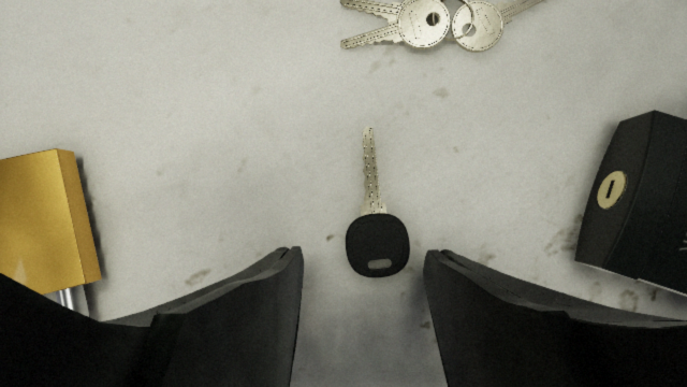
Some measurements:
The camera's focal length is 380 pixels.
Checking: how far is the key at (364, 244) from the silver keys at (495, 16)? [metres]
Roughly 0.103 metres.

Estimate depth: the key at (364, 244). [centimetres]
Close to 14.6 centimetres.

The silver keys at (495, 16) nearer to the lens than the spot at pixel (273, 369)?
No.

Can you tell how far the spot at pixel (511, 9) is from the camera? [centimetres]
Maybe 14.9 centimetres.

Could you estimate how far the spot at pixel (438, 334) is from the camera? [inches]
Estimated at 4.6 inches.

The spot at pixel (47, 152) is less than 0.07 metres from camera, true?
No.

